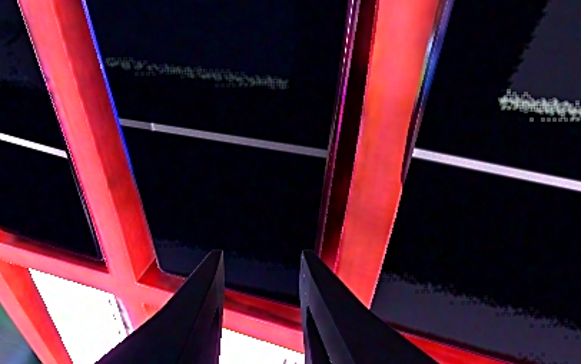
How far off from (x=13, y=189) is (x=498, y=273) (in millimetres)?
215

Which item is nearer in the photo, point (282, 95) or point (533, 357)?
point (282, 95)

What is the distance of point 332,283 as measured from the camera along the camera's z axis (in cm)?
7.9

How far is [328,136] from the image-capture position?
0.346ft

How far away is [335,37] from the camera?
0.087 metres

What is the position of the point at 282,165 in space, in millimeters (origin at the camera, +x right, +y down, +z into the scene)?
(-3, -6, 116)

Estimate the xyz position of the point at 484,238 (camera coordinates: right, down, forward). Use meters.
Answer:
(0.056, 0.016, 0.111)

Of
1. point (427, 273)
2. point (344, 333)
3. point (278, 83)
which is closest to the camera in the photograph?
point (344, 333)

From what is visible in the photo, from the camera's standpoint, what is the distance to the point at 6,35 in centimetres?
12.2

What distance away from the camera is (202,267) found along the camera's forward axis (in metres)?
0.084

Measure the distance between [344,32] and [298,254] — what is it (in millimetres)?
86

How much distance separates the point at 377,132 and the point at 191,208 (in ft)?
0.258

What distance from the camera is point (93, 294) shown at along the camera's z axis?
8.39 inches

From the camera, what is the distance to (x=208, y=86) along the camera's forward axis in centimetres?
10.3

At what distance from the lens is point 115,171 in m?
0.143

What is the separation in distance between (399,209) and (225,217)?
64 millimetres

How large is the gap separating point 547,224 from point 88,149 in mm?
152

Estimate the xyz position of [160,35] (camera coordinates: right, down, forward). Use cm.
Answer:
(-3.7, -4.1, 9.5)

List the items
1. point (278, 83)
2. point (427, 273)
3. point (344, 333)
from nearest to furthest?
point (344, 333)
point (278, 83)
point (427, 273)

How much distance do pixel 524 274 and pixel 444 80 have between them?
69mm

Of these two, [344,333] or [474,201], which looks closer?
[344,333]

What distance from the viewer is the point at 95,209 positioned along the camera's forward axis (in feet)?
0.497
